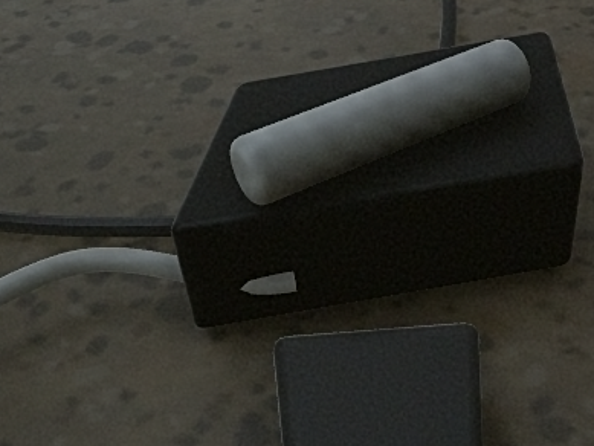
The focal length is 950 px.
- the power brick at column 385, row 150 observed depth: 23.0 cm
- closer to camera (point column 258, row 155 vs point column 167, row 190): point column 258, row 155
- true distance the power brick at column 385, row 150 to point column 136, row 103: 13.0 cm
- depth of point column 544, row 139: 23.6 cm
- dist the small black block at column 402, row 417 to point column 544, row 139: 8.6 cm
